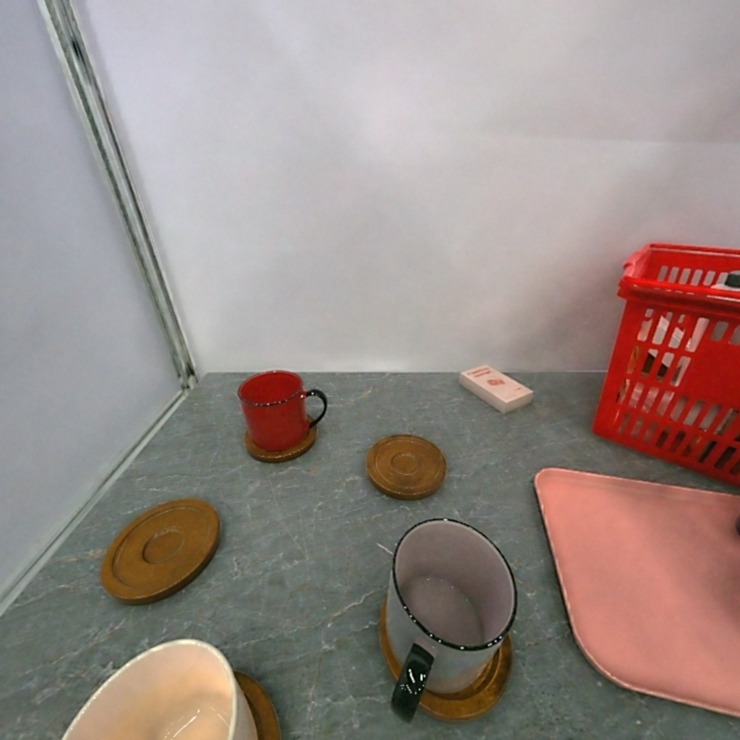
> Is the red basket seen at (720,365) farther from the camera than the grey cup seen at (465,597), or is it the other way around?
Options: the red basket | the grey cup
the red basket
> I need to know which of the surface at (81,543) and the surface at (257,690) is farther from the camera.
Options: the surface at (81,543) | the surface at (257,690)
the surface at (81,543)
> what is distance of the red cup seen at (270,395) to the camera
Options: 213.3 centimeters | 437.5 centimeters | 104.0 centimeters | 50.7 centimeters
50.7 centimeters
> Which of the two, the surface at (260,666) or the brown coaster seen at (399,462), is further from the camera?
Options: the surface at (260,666) | the brown coaster seen at (399,462)
the brown coaster seen at (399,462)
> ok so the surface at (188,734) and the surface at (714,548), which one is further away from the camera in this shot
Options: the surface at (714,548) | the surface at (188,734)
the surface at (714,548)
> Depth of the surface at (218,498) minus depth of the surface at (247,692)?
Options: 9.3 centimeters | 16.5 centimeters
16.5 centimeters
> How far from the red basket seen at (720,365) is the brown coaster seen at (399,462)?
Options: 38.9 centimeters | 57.5 centimeters
38.9 centimeters
